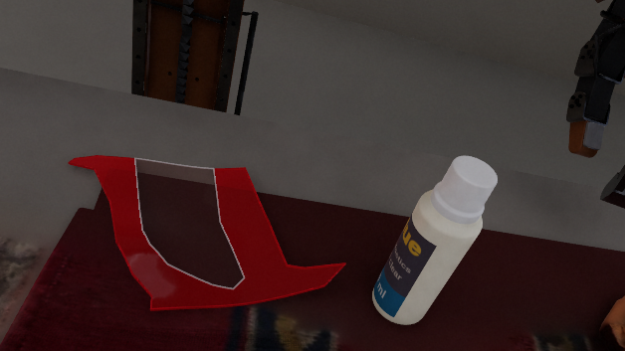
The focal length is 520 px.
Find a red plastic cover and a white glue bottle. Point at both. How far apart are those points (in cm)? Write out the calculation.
Red plastic cover: at (236, 261), depth: about 40.0 cm
White glue bottle: at (406, 280), depth: about 37.3 cm
Difference across the image: about 12.9 cm
Depth difference = 40.0 - 37.3 = 2.7 cm
Total distance = sqrt(difference across the image^2 + depth difference^2) = sqrt(12.9^2 + 2.7^2) = 13.2 cm
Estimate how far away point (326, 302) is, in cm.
40.3
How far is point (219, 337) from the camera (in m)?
0.353
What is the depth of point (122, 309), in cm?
34.5
